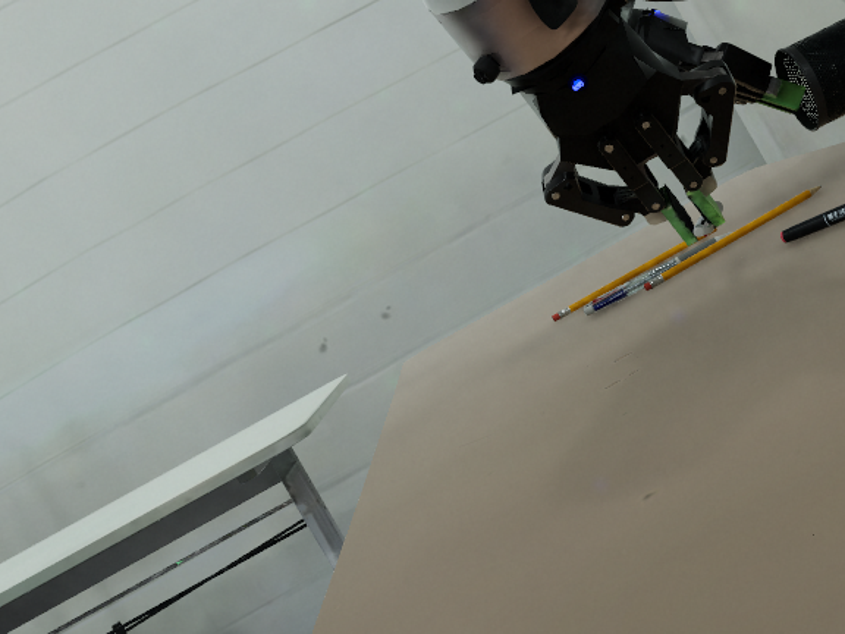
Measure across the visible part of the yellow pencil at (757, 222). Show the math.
Real size ≈ 18.2 cm
Edge pixels: (644, 288), (821, 186)
Size in pixels = √((821 − 644)² + (288 − 186)²) = 204 px
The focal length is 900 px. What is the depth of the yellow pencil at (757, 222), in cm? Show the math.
Distance from the camera = focal length × real size / size in pixels = 900 × 18.2 / 204 = 80.3 cm
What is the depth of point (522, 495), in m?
0.392
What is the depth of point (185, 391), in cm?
235.3
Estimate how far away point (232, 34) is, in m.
2.310
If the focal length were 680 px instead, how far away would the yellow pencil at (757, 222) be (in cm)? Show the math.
Distance from the camera = focal length × real size / size in pixels = 680 × 18.2 / 204 = 60.7 cm
